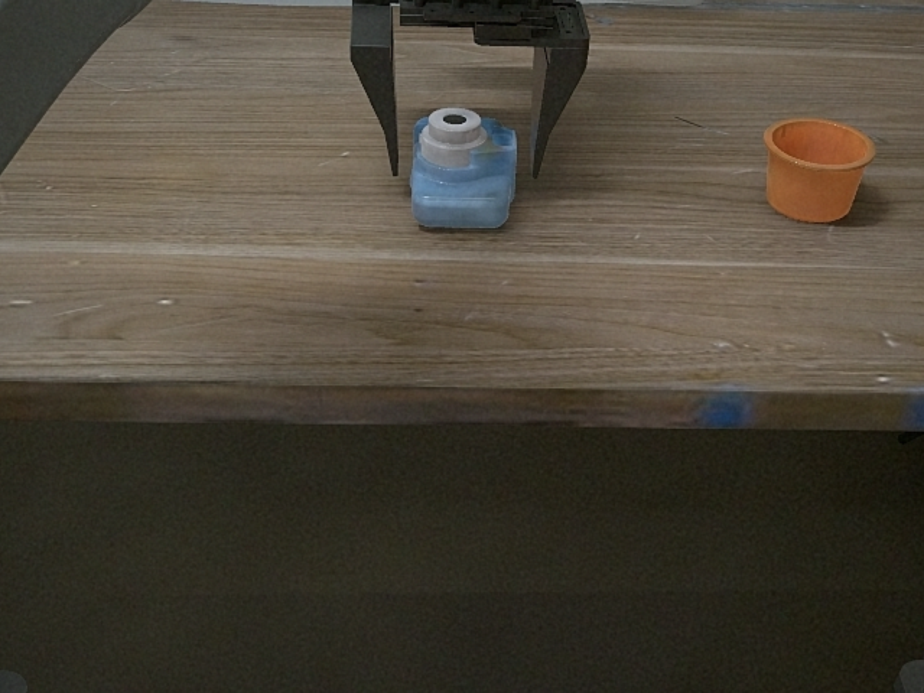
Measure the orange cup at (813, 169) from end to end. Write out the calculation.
Real size: about 5.3 cm
Edges: (766, 169), (864, 169)
Apparent size = 864 - 766 = 98 px
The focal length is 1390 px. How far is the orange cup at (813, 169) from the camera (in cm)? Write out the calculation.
Depth = focal length * real size / apparent size = 1390 * 5.3 / 98 = 75.2 cm
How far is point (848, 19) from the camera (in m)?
1.035
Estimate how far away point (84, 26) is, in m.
0.461
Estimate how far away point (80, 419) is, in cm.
64.1
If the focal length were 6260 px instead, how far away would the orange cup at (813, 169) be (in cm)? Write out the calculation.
Depth = focal length * real size / apparent size = 6260 * 5.3 / 98 = 338.6 cm
